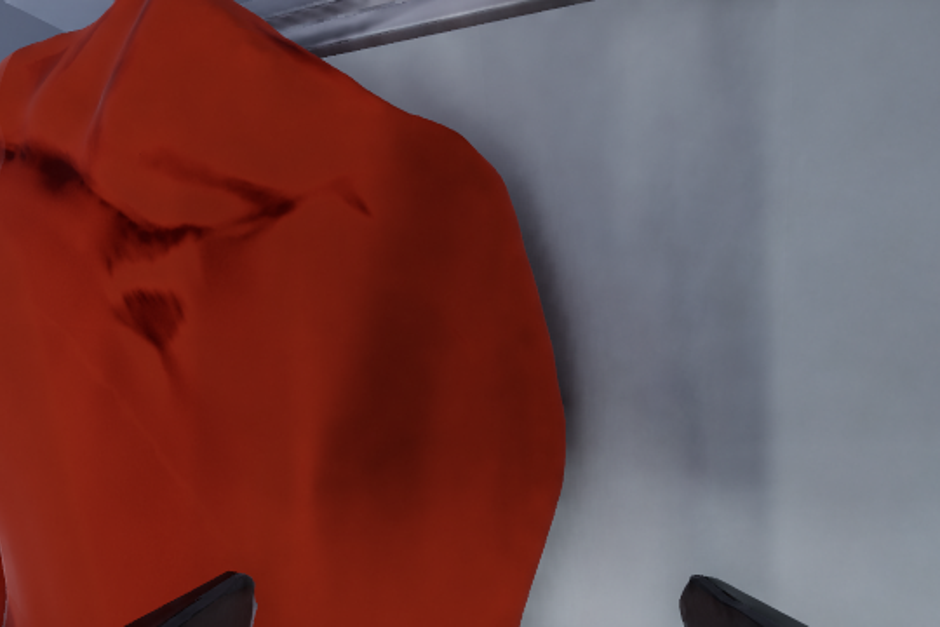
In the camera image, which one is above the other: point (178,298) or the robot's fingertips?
point (178,298)
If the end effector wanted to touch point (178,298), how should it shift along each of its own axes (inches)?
3.0 inches to the left, 1.0 inches up, 2.4 inches forward
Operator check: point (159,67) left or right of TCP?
left
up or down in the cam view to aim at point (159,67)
up
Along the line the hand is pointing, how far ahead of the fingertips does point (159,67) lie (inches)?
about 3.4 inches
